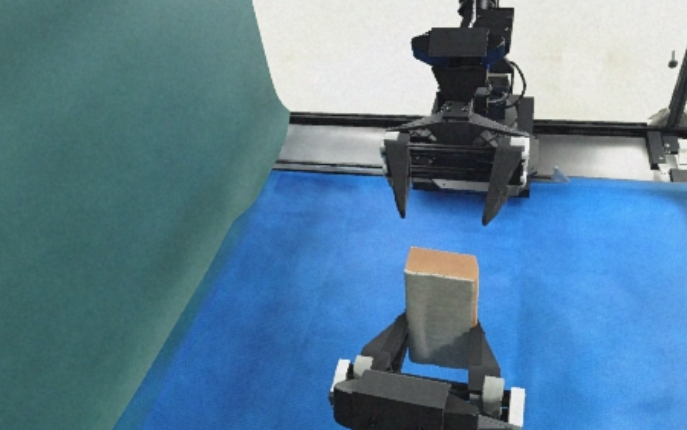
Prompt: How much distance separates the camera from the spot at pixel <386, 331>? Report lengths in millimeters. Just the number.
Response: 476

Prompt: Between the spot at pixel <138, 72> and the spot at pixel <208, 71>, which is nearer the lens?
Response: spot at pixel <138, 72>

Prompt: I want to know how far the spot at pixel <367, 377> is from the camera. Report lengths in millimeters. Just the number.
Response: 352

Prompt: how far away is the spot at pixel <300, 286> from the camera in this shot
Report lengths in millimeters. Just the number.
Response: 817

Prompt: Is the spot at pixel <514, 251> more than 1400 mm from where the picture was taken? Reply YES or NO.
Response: NO.

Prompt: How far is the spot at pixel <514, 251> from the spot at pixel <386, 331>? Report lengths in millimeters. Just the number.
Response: 401

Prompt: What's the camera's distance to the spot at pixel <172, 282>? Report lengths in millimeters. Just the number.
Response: 808

